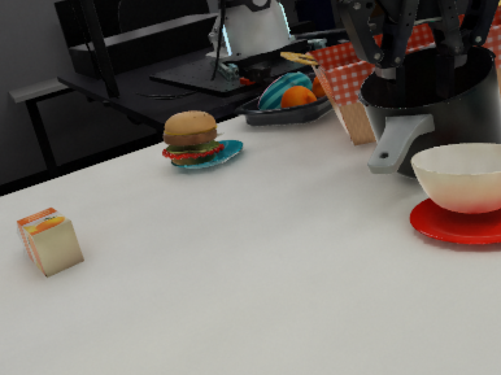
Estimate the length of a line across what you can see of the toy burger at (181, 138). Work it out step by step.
Physical size ≈ 6.6 cm
Edge pixels: (163, 138), (215, 138)
Size in the image = 215 − 163 = 52 px
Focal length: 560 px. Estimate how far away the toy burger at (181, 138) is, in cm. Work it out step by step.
Depth = focal length × physical size / size in the image = 560 × 6.6 / 52 = 71.1 cm
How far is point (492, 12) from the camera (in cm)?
47.9
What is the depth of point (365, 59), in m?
0.486
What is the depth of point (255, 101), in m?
0.904
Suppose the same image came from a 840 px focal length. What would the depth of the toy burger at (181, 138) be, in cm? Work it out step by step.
Depth = focal length × physical size / size in the image = 840 × 6.6 / 52 = 106.6 cm
